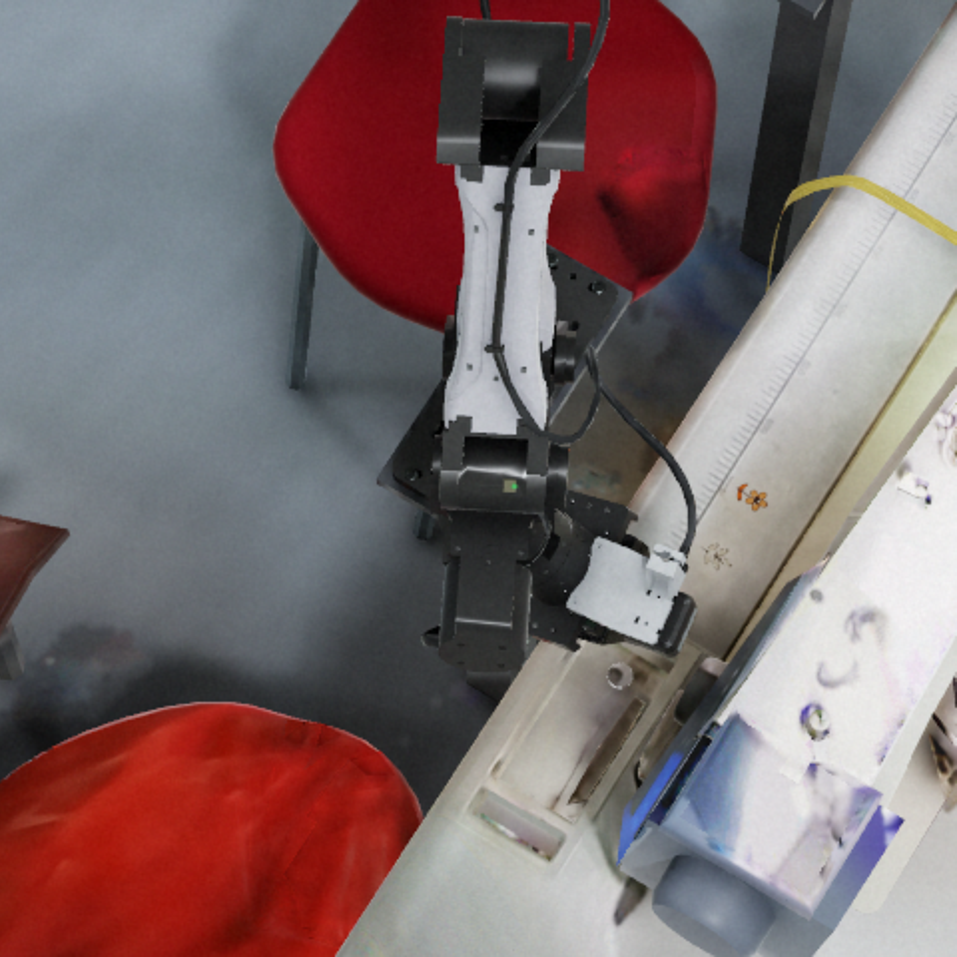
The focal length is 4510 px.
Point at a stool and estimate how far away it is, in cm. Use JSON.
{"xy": [300, 327], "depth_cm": 380.2}
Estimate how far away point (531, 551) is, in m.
2.93
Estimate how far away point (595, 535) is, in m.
2.98
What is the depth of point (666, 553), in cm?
292.4
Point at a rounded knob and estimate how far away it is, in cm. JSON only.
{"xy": [694, 904], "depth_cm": 281.8}
